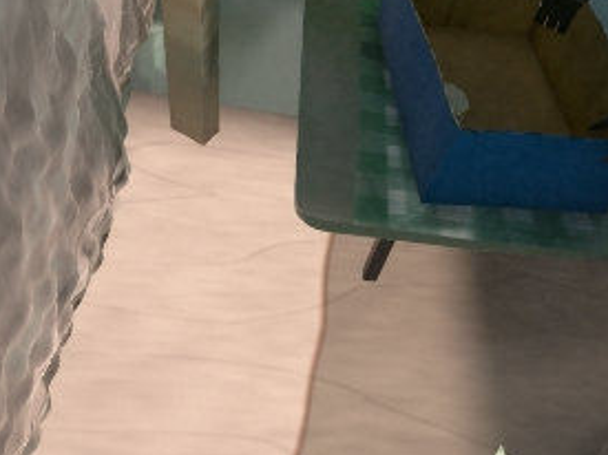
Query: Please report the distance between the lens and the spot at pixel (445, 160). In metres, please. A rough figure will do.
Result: 0.58 metres
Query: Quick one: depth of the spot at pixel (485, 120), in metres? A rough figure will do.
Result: 0.73 metres
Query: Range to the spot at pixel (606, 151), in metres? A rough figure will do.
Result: 0.58 metres
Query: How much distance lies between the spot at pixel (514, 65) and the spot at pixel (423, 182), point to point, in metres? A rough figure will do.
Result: 0.29 metres
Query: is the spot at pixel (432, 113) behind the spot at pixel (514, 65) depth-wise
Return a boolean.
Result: false
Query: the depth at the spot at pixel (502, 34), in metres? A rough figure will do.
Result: 0.84 metres
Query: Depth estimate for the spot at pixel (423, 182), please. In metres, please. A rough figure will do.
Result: 0.63 metres
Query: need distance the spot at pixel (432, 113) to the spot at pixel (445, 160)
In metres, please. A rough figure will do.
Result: 0.06 metres
